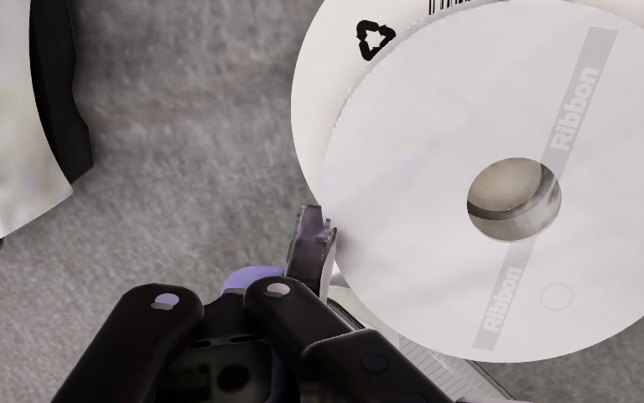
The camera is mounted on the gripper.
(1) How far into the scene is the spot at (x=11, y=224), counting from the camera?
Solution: Approximately 189 mm.
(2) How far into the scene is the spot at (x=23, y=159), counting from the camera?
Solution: Approximately 191 mm.
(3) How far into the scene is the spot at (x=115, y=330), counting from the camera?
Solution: Approximately 102 mm.
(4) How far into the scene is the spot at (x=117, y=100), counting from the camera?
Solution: Approximately 219 mm.
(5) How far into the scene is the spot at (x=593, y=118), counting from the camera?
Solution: Approximately 131 mm.
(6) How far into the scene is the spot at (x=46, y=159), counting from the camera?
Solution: Approximately 201 mm.
